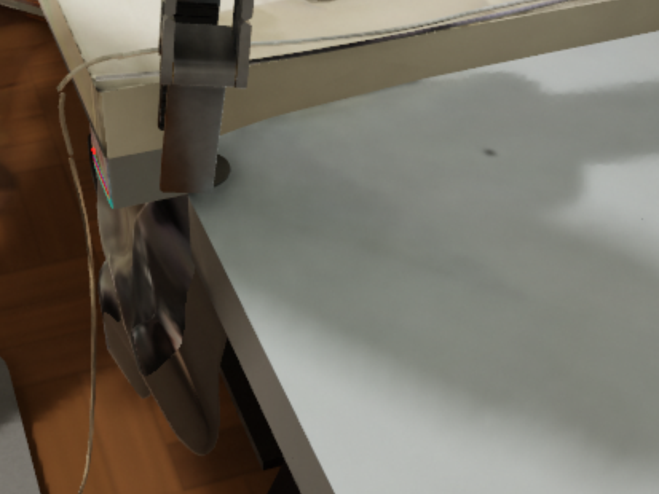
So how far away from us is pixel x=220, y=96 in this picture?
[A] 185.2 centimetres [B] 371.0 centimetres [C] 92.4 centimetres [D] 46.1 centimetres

D

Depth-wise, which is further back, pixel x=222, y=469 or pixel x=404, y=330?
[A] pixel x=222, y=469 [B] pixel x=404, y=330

A

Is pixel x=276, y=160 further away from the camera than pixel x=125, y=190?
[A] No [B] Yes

A

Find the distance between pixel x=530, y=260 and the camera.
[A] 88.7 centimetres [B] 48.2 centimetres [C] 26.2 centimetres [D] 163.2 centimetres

B

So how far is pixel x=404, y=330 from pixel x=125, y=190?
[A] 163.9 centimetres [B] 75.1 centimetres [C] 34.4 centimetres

C

